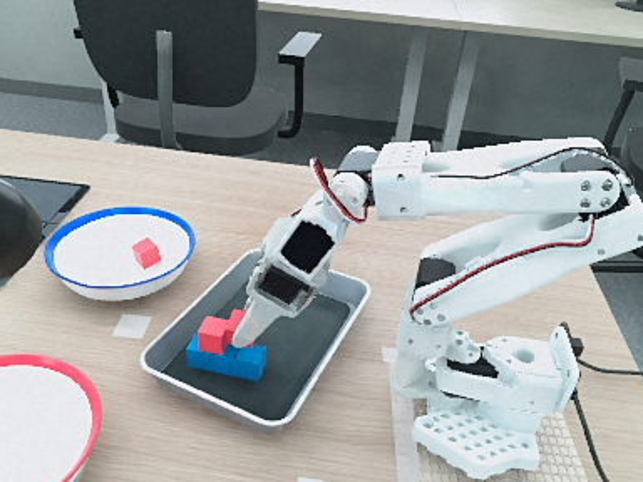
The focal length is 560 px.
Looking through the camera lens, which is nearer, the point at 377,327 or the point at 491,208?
the point at 491,208

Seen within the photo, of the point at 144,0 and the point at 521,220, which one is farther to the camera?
the point at 144,0

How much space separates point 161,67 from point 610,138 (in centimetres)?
127.8

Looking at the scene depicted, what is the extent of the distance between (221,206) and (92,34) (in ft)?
3.138

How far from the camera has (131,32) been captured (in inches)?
53.95

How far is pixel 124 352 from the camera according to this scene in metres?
0.478

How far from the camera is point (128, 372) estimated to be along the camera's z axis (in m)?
0.460

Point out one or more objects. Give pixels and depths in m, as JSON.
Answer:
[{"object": "red block", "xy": [211, 333], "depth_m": 0.442}, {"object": "grey tray", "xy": [169, 347], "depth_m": 0.470}, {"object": "blue rimmed white dish", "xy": [97, 270], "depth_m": 0.562}, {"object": "blue block", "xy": [196, 357], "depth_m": 0.457}]

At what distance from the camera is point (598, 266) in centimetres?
182.1

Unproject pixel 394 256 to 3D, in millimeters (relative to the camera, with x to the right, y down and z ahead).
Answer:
(82, 18, 632)

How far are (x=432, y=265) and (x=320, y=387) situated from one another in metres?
0.153

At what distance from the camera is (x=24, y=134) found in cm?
82.7

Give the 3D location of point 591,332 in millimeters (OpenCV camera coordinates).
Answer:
(262, 88, 550)

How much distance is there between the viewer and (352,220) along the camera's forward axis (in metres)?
0.316

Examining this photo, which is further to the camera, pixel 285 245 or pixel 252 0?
pixel 252 0

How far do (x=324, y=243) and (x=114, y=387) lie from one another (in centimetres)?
22.6

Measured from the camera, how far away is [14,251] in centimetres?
15.7

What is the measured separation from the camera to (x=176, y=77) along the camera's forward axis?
4.692 ft
